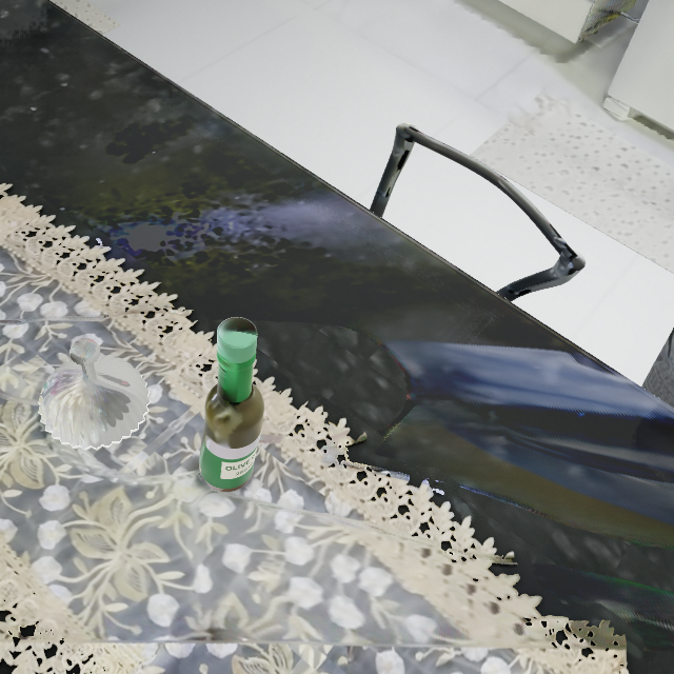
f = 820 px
Q: What's the camera depth reading for the surface at 228,401?
A: 695 mm
Q: 580 mm — is the surface at 153,459 closer than that to the camera?
A: No
Q: Based on this photo, what's the distance between the surface at 221,475 and the surface at 540,552?
A: 323 mm
